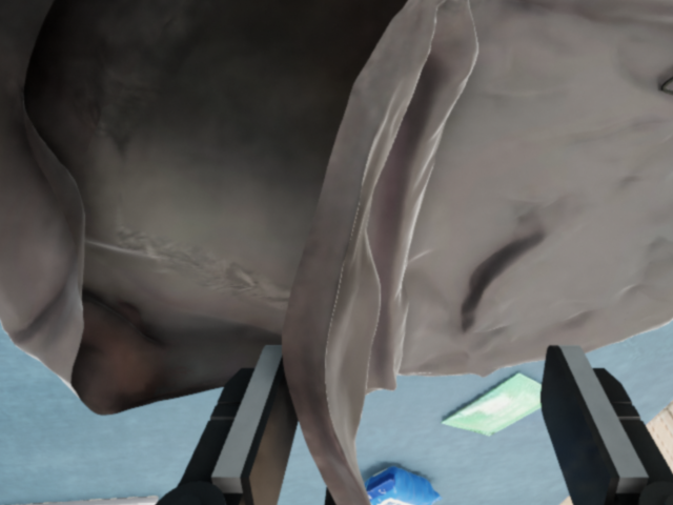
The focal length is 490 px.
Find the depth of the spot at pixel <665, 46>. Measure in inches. ~8.5 in
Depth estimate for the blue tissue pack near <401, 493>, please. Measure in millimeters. ~538 mm
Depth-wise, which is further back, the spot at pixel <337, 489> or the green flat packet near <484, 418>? the green flat packet near <484, 418>
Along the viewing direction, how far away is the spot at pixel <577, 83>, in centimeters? ~21.8 cm
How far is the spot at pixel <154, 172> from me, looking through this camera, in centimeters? ~24.3 cm
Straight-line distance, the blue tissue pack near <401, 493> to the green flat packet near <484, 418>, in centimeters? ~13.0 cm
